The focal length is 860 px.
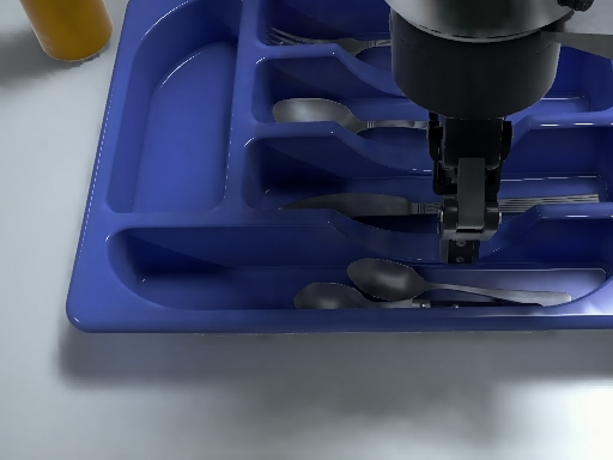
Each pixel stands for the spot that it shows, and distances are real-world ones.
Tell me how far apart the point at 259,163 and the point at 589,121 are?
210 millimetres

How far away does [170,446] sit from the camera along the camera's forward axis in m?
0.49

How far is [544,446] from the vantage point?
475mm

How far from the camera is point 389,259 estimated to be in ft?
1.76

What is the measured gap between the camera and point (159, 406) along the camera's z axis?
508 millimetres

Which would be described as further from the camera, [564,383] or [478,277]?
[478,277]

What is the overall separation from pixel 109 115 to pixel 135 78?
0.04 m

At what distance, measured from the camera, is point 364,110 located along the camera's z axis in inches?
24.14

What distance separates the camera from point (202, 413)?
1.650 feet

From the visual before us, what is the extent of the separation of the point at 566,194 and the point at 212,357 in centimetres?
25.0

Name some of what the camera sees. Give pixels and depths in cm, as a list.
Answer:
- steel teaspoon (371,274): 53.3 cm

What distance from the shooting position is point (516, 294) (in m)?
0.52

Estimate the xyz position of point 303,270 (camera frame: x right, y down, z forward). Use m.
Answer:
(-0.002, 0.025, 0.547)

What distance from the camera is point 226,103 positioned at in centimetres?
62.8

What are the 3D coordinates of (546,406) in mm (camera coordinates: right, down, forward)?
(135, 100, 487)

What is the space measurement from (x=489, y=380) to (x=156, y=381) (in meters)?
0.20

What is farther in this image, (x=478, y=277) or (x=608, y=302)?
(x=478, y=277)
